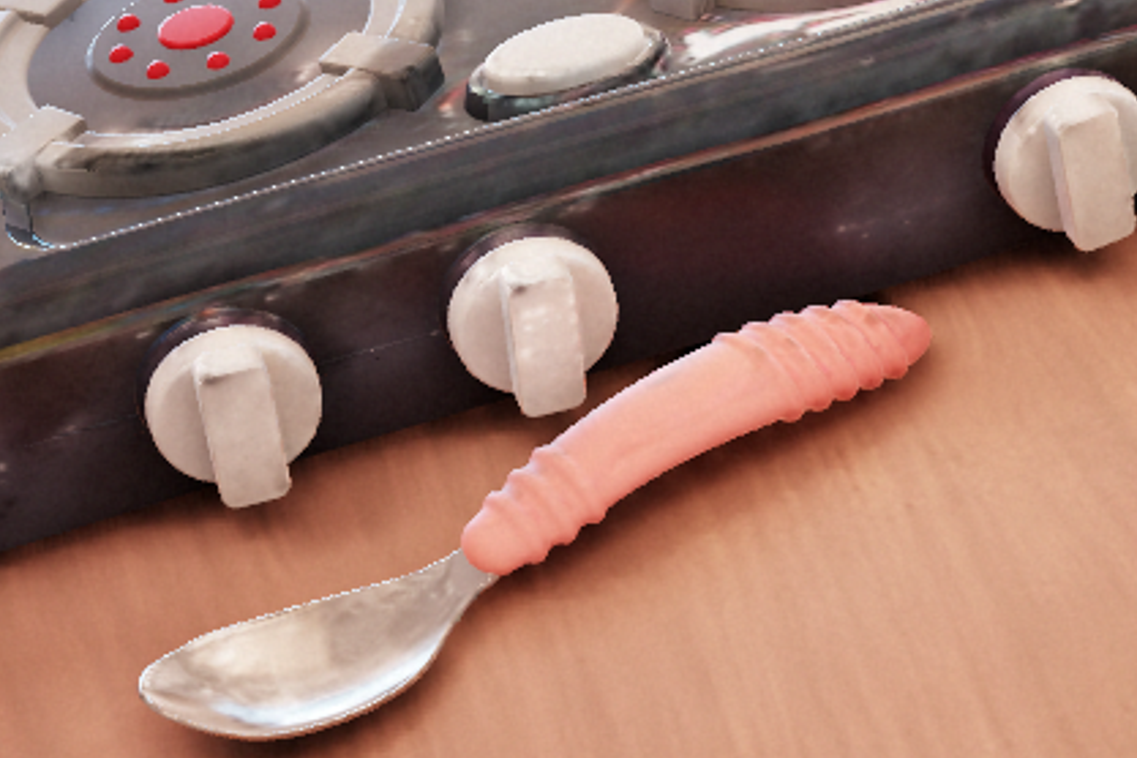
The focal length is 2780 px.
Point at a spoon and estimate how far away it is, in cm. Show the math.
Pixel: (407, 628)
Edge pixels: (191, 727), (909, 311)
Size in pixels = √((909 - 191)² + (727 - 311)²) = 830 px
True size ≈ 12.7 cm
Distance from the camera = focal length · true size / size in pixels = 2780 · 12.7 / 830 = 42.5 cm
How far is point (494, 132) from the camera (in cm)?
43.4
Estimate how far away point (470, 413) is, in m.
0.452
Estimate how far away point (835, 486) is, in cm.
42.5
